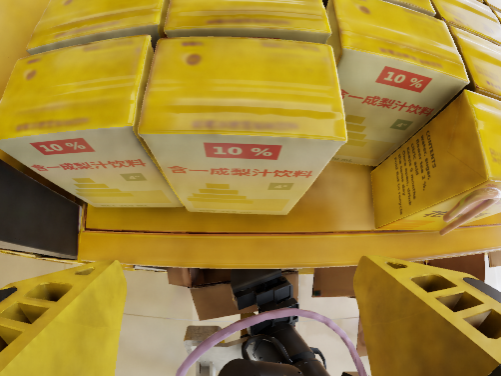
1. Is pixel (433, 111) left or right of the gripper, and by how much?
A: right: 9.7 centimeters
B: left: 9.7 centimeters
A: right: 9.7 centimeters
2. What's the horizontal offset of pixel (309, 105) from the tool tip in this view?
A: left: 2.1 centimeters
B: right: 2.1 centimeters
B: right: 2.1 centimeters
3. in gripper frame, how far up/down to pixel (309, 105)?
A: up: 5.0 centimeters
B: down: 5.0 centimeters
A: up: 5.0 centimeters
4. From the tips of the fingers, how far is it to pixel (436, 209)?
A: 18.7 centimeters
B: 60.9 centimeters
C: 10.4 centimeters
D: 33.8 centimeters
C: 10.4 centimeters
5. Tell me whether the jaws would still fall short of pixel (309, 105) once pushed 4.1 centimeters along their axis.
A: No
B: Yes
A: No
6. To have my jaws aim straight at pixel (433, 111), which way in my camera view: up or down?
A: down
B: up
B: up
